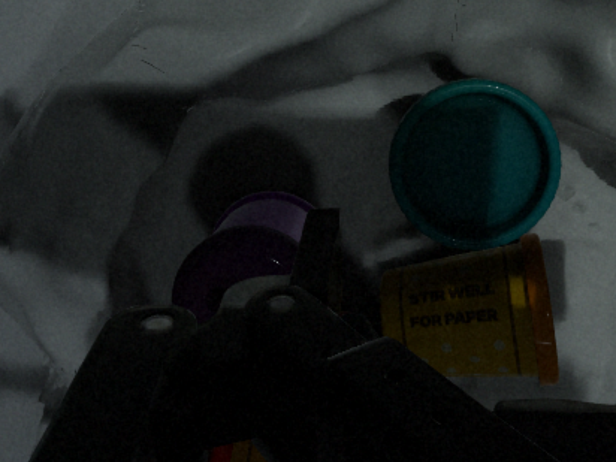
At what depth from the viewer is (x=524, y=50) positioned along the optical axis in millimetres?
222

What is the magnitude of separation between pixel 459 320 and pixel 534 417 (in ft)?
0.45

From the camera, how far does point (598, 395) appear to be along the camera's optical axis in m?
0.28

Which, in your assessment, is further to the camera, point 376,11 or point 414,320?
point 414,320

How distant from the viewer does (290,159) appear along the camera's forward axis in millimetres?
262

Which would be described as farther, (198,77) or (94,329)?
(94,329)

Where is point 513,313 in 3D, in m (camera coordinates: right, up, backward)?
(0.065, -0.026, -0.226)

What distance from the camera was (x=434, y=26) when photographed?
0.20 metres

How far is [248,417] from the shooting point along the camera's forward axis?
0.12m

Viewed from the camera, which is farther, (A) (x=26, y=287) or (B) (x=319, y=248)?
(A) (x=26, y=287)

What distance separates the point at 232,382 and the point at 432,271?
0.462 ft

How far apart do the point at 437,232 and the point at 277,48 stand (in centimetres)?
7.2

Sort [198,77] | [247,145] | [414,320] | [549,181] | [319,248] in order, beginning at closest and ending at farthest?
[319,248]
[198,77]
[549,181]
[414,320]
[247,145]

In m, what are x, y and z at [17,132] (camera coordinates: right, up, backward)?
(-0.080, 0.028, -0.206)

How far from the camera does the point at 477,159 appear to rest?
0.21 metres

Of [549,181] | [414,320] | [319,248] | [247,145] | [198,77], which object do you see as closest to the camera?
[319,248]

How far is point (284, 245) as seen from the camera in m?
0.22

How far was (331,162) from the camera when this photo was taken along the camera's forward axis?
263 millimetres

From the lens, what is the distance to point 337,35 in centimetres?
19.1

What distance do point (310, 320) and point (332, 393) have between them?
1.8cm

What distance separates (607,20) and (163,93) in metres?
0.13

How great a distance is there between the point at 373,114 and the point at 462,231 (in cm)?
6.3

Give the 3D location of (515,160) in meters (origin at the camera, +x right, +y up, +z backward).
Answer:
(0.062, 0.021, -0.209)
